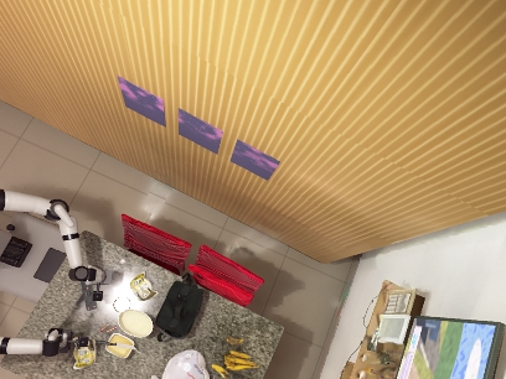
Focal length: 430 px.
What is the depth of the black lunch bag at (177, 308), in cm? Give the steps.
Physical size ≈ 18.4 cm
Edge pixels: (163, 302), (197, 318)
Size in the image = √((197 − 163)² + (318 − 302)²) = 38 px
Depth = focal length × physical size / size in the image = 430 × 18.4 / 38 = 208.2 cm
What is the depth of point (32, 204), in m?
1.701
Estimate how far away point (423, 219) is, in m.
1.722
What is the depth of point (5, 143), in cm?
289.3
